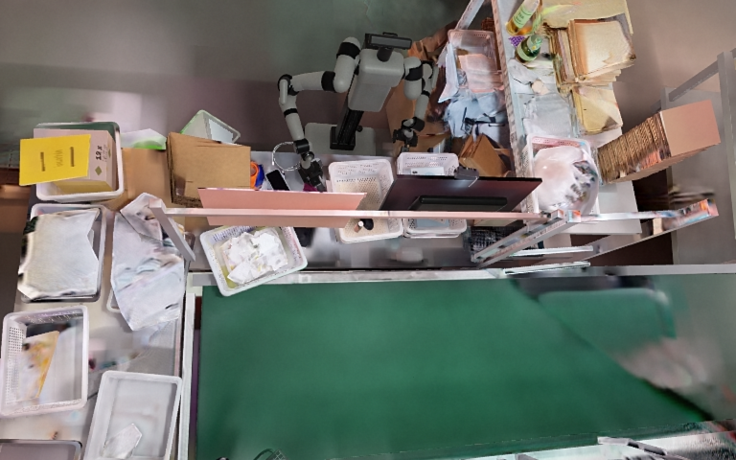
Tell me how far into the scene the point at (499, 162) sits, measured from the camera.
Options: 10.24 meters | 20.07 meters | 2.66 meters | 5.22 meters
2.66 meters
What's the depth to the point at (69, 412)?
Options: 2.04 meters | 4.36 meters
2.04 meters
Say whether the green conveyor belt at (357, 336) sits closer to the lens than the point at (655, 131) does.
Options: Yes | No
No
